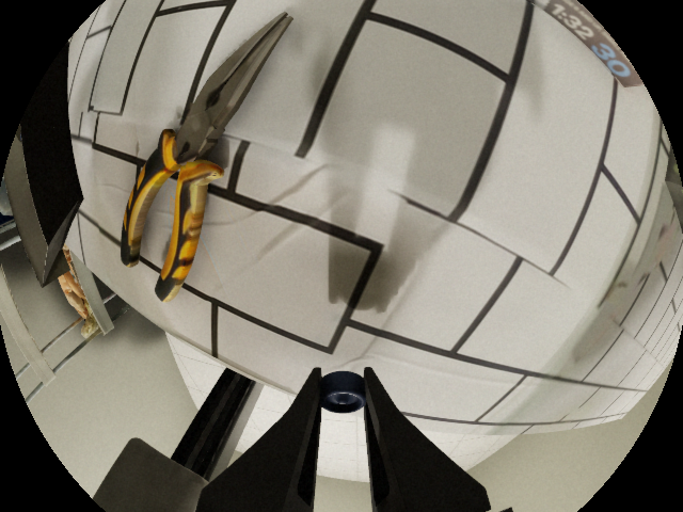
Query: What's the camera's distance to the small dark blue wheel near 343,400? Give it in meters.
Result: 0.089
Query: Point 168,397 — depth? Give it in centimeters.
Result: 119.8
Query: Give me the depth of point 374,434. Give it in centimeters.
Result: 7.9
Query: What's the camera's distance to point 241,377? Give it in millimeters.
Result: 561
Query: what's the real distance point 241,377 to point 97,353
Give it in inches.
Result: 35.3
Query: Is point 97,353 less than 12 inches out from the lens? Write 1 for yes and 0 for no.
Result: 0
